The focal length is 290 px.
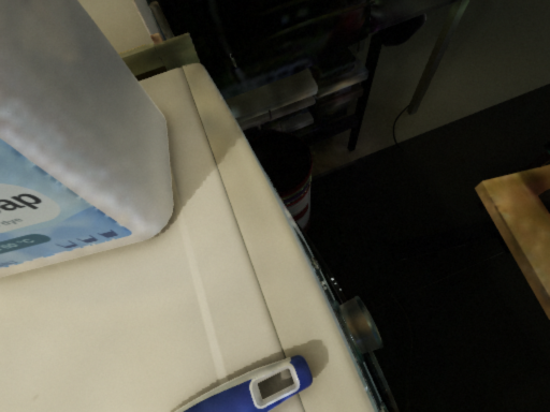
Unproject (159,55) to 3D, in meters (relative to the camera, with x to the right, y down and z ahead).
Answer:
(-0.174, -0.227, 0.436)

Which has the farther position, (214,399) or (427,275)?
(427,275)

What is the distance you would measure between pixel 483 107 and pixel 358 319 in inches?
67.62

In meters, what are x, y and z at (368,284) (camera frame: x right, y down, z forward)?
(0.387, 0.325, 1.192)

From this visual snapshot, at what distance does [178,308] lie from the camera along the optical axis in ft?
0.762

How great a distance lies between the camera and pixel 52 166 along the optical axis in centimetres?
15.8

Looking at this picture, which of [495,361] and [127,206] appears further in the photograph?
[495,361]

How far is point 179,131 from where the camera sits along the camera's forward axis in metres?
0.307

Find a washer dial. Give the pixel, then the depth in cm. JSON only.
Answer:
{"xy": [362, 317], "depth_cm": 26.3}

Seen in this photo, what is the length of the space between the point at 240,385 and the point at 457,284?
1247 mm

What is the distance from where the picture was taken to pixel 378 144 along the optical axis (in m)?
1.479

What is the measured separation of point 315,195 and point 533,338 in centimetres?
97.7

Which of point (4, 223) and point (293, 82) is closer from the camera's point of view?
point (4, 223)

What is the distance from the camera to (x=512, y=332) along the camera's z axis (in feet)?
3.512

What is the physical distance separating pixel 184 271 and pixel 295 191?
64.9 cm

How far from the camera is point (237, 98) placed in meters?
0.893

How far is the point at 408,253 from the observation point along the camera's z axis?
1.125 meters

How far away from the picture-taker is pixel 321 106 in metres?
1.076
